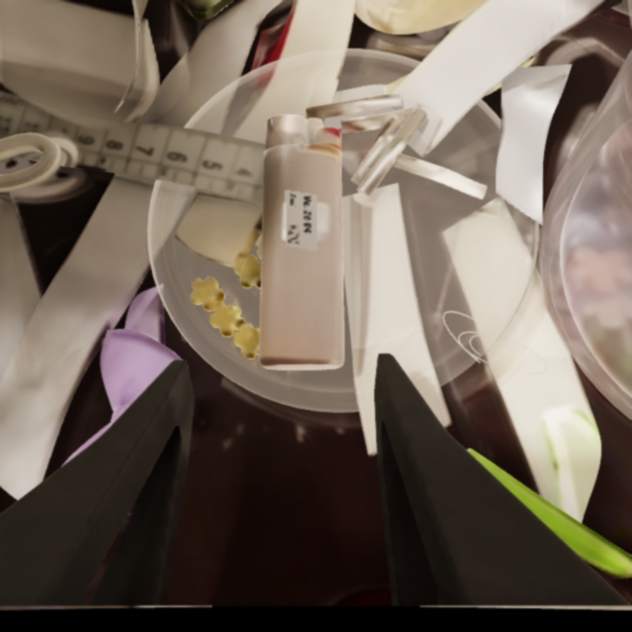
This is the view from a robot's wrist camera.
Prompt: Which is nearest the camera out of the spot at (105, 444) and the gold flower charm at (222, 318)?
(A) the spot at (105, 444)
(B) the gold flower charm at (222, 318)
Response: A

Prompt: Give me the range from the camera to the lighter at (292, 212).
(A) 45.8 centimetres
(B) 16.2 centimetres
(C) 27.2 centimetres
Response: B

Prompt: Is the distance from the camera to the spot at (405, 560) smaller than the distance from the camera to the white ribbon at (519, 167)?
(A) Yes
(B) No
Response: A

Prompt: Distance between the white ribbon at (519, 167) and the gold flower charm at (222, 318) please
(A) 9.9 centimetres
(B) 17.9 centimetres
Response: A

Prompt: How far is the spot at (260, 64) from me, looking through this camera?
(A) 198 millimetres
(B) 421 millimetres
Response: A

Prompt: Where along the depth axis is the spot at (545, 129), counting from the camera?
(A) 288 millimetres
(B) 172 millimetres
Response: B

